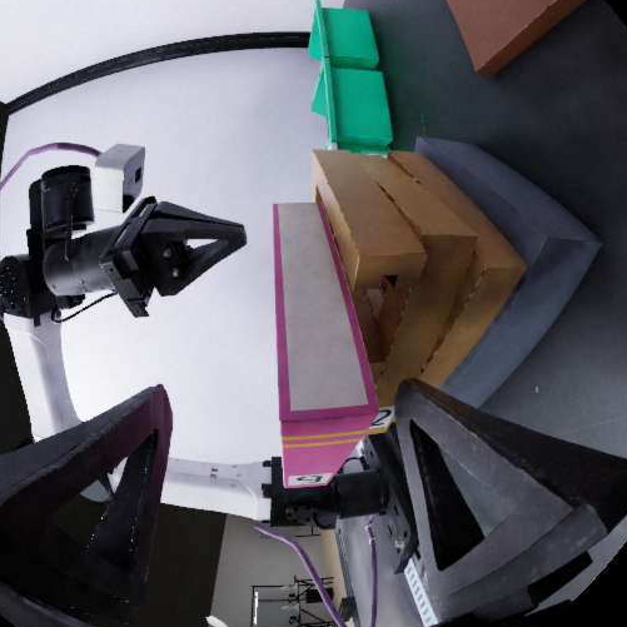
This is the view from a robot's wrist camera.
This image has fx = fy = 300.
| camera range gap the spot at pixel (209, 344) over the book near (334, 426) | 51.3 cm |
| nearest to cam (the spot at pixel (501, 254)|the spot at pixel (195, 65)) | The spot at pixel (501, 254) |
| camera-to-stock box near (516, 331) distance | 12.6 cm |
